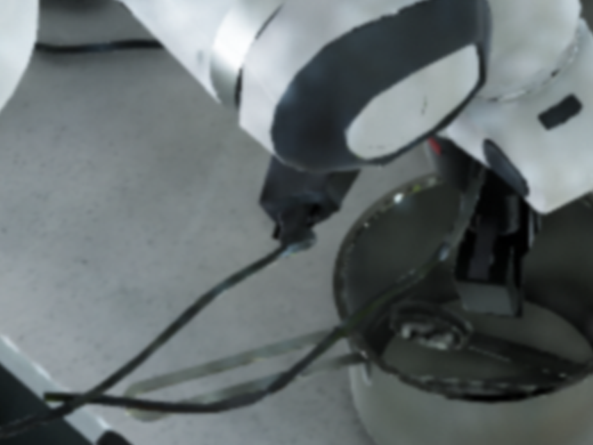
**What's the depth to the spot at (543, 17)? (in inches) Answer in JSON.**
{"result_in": 33.7}

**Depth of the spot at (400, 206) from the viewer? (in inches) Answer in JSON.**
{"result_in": 43.9}

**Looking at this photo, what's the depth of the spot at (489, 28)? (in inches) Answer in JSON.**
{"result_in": 32.4}

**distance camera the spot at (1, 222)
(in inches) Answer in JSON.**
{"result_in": 49.7}

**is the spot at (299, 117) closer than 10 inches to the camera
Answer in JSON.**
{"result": false}

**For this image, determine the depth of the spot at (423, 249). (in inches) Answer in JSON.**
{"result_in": 45.4}

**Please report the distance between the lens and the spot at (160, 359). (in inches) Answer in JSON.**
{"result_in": 46.2}

